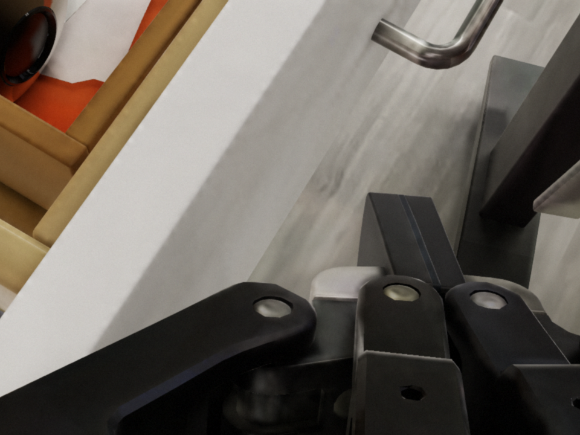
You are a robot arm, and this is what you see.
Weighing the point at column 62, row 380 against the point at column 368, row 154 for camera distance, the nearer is the point at column 62, row 380.
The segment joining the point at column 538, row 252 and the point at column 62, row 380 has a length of 1016 mm.
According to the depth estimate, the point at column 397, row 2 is 327 mm from the camera.
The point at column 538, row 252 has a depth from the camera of 1068 mm.
